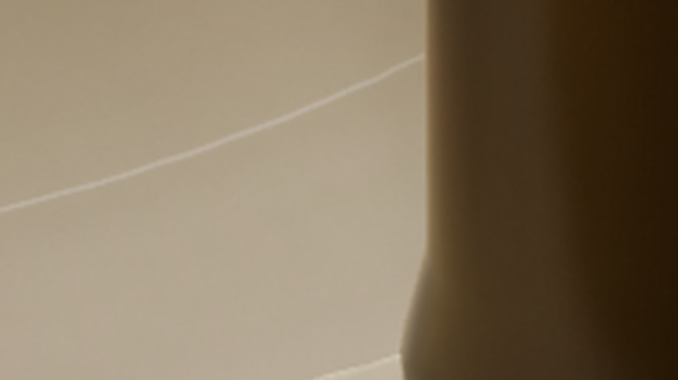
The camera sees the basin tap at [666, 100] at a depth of 0.35 m.
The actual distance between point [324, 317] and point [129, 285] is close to 0.03 m.
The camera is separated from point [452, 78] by 0.36 m.
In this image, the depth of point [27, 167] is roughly 0.66 m.
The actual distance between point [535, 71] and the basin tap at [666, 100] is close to 0.01 m.
